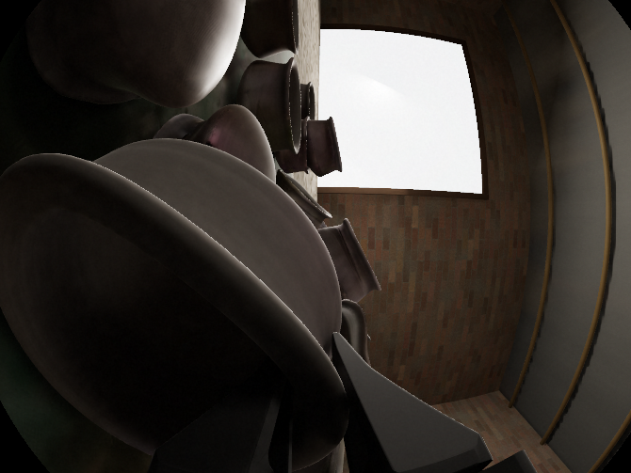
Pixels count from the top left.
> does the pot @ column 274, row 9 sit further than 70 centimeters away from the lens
No
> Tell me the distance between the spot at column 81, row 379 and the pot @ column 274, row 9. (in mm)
Straight line: 477 millimeters.
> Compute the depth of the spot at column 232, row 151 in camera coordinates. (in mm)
Its depth is about 208 millimeters.
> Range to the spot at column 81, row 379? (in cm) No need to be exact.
9 centimeters from the camera.
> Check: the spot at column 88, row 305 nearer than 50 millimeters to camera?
No
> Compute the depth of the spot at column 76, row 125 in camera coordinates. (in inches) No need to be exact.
That's 4 inches.
